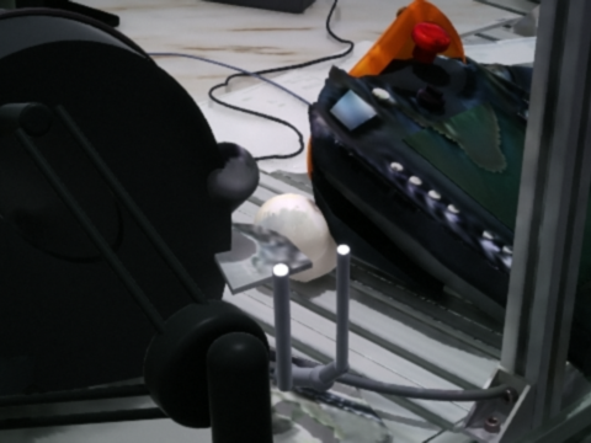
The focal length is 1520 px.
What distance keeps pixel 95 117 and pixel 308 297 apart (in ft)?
0.88

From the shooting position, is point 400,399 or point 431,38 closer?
point 400,399

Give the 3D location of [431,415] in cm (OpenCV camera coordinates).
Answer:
(8.6, 12.2, 96.1)

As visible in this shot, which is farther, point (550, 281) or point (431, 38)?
point (431, 38)

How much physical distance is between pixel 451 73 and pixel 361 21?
445mm

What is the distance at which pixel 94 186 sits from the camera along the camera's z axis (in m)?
0.91

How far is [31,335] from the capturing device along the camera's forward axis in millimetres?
932

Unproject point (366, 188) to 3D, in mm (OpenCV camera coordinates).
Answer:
(49, -22, 1047)

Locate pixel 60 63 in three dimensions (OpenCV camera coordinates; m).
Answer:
(-0.131, -0.088, 0.848)

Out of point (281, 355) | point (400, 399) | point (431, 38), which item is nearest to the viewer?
point (281, 355)

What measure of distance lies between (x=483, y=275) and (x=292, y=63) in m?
0.55

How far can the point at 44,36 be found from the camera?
845 mm

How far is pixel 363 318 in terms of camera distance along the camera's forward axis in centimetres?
106.2

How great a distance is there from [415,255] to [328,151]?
3.78 inches

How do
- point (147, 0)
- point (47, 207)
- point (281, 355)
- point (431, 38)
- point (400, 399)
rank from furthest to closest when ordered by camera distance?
point (147, 0) → point (431, 38) → point (400, 399) → point (47, 207) → point (281, 355)

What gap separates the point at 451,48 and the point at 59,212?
413mm

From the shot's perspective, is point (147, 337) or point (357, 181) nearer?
point (147, 337)

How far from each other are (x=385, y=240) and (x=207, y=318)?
0.44 m

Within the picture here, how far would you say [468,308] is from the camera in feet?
3.54

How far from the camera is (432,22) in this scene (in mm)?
1196

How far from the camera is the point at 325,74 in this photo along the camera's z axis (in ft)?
4.81

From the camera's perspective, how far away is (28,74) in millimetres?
842

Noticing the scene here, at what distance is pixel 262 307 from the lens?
3.519 feet
